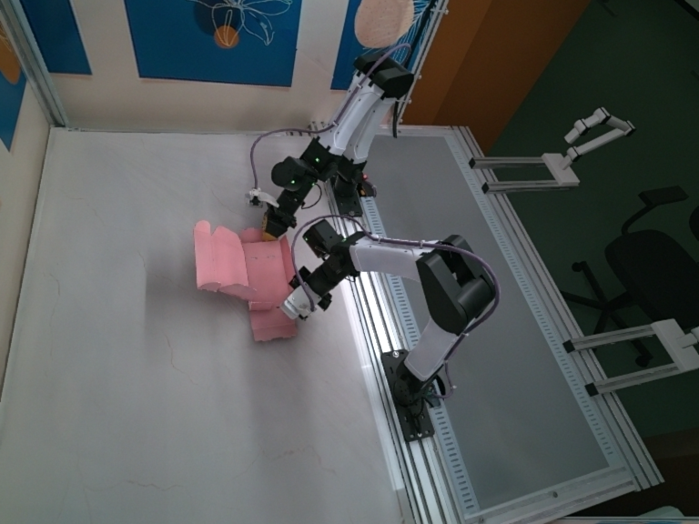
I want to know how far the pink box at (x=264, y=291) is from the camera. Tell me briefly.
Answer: Roughly 96.7 cm.
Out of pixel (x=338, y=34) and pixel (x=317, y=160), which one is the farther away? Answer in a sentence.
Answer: Pixel (x=338, y=34) is the farther one.
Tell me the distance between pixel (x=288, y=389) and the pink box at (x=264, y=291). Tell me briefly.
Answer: About 24.2 cm apart.
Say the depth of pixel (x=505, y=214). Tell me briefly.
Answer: 132.9 cm, roughly.
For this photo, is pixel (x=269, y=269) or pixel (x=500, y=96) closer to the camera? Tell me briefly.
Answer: Pixel (x=269, y=269), it seems.
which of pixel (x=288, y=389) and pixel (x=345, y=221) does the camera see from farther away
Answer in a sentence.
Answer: Pixel (x=345, y=221) is the farther one.
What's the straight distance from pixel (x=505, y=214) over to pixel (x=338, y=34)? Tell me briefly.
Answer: Close to 76.3 cm.
